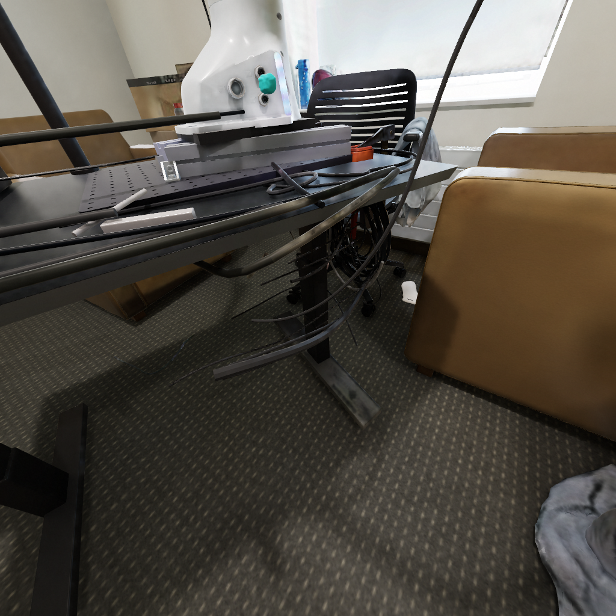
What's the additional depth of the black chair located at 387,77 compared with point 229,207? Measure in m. 0.696 m
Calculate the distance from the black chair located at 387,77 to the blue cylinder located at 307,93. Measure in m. 0.709 m
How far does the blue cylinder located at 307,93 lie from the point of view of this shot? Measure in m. 1.519 m
